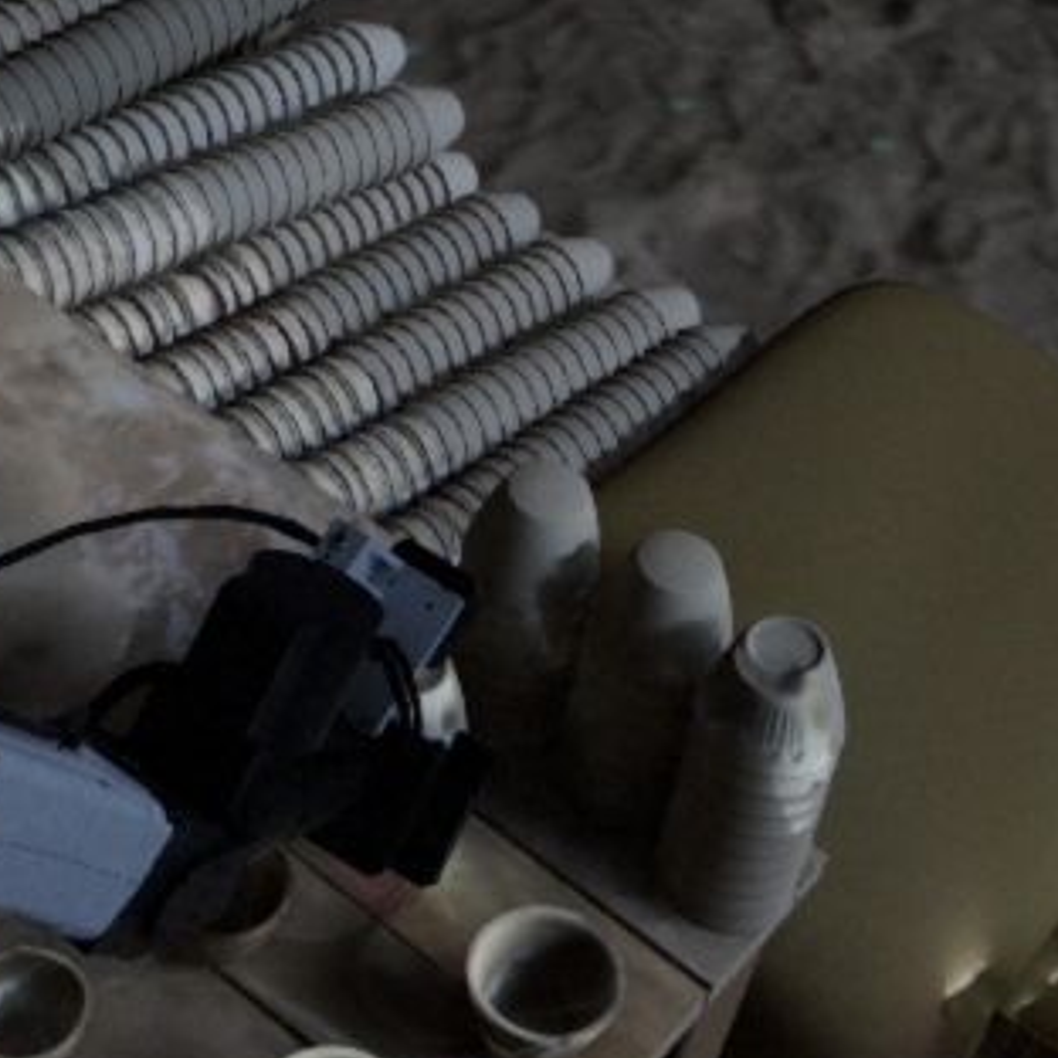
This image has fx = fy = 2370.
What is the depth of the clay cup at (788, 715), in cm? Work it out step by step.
True span ≈ 6.9 cm
Endpoints: (724, 651), (832, 759)
Span in pixels = √((832 - 724)² + (759 - 651)²) = 153 px
Distance from the camera = focal length × true span / span in pixels = 2370 × 6.9 / 153 = 106.9 cm
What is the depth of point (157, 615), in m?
1.179
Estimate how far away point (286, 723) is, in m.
0.898
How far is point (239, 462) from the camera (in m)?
1.269
